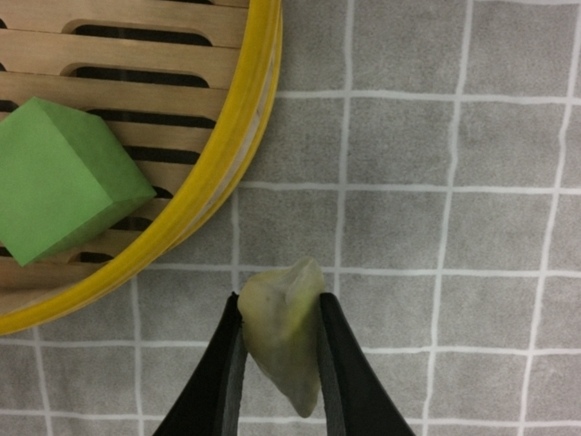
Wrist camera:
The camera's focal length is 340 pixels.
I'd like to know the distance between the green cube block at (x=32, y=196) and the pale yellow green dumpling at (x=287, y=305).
3.0 inches.

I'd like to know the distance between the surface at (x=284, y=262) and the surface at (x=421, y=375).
3.4 inches.

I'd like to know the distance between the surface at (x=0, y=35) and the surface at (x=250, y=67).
4.0 inches.

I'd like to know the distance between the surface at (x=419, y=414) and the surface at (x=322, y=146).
5.5 inches.

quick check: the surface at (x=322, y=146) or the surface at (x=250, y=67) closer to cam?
The surface at (x=250, y=67).

